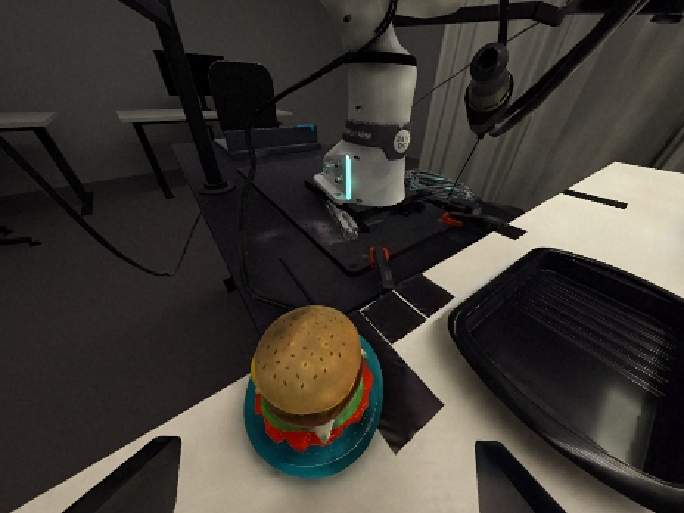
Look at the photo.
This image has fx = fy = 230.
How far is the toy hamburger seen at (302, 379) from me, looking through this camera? 12.4cm
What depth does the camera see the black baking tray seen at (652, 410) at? 16.9cm
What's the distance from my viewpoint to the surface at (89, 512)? 4.9cm
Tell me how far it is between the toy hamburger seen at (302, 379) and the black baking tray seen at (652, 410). 26.1cm
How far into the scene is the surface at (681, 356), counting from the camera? 19.2cm
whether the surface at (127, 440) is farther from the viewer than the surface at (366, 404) yes
